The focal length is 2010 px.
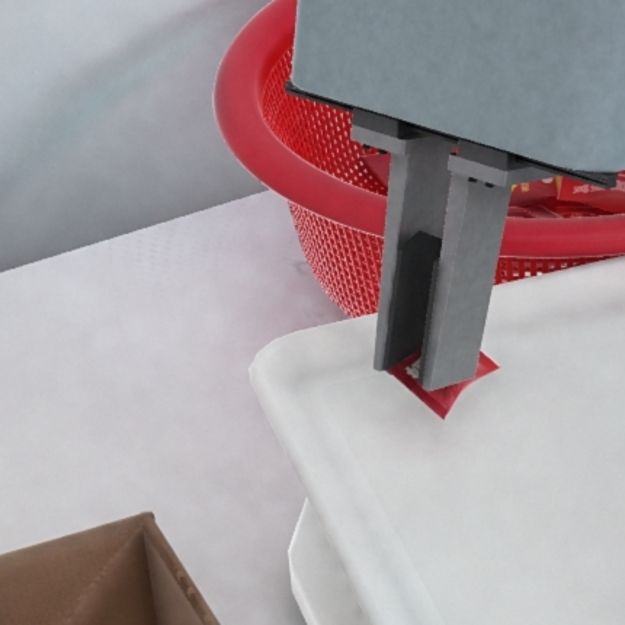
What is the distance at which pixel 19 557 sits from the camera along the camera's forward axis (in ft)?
2.532

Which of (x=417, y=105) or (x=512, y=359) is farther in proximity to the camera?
(x=512, y=359)

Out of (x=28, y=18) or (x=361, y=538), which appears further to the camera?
(x=28, y=18)

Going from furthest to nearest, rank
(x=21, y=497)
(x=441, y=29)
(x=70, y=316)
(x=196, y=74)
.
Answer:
(x=196, y=74), (x=70, y=316), (x=21, y=497), (x=441, y=29)

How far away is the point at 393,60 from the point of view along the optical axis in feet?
2.493

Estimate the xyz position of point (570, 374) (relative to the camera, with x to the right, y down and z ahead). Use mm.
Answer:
(109, 26, 848)

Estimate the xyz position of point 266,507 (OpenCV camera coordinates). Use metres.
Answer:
(-0.022, 0.093, 0.952)

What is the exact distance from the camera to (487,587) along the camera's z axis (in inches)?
29.22

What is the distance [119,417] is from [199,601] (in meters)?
0.282

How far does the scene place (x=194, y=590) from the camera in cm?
75.2

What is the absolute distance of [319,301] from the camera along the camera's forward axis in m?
1.094

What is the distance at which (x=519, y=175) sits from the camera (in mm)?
746

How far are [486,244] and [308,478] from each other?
0.114 meters

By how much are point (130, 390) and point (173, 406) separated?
0.093 ft

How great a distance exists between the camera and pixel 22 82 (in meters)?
1.133

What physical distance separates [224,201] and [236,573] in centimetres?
36.1

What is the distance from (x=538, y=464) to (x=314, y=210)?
20.1cm

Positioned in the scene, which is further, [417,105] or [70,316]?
[70,316]

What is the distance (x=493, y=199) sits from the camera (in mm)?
772

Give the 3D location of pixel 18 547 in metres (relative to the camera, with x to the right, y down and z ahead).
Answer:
(-0.138, 0.110, 0.940)

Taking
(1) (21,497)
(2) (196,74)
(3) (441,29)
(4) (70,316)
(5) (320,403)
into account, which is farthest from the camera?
(2) (196,74)

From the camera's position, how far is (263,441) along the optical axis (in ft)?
3.263

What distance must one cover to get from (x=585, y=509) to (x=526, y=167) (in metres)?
0.135
